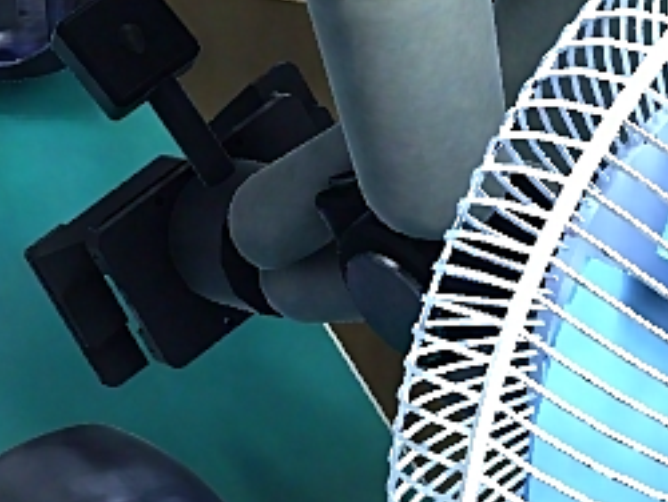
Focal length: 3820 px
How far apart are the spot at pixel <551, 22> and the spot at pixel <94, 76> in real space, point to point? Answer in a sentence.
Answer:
A straight line from the spot at pixel <551, 22> to the spot at pixel <94, 76> would be 0.22 m long.
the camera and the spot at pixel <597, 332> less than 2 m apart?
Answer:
yes
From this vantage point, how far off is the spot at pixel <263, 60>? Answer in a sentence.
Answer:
The distance from the camera to the spot at pixel <263, 60> is 2.08 m.
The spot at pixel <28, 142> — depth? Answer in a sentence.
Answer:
The distance from the camera to the spot at pixel <28, 142> is 1.78 m.
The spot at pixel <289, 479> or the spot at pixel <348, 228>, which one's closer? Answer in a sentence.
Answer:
Checking the spot at pixel <348, 228> against the spot at pixel <289, 479>, the one with less depth is the spot at pixel <348, 228>.
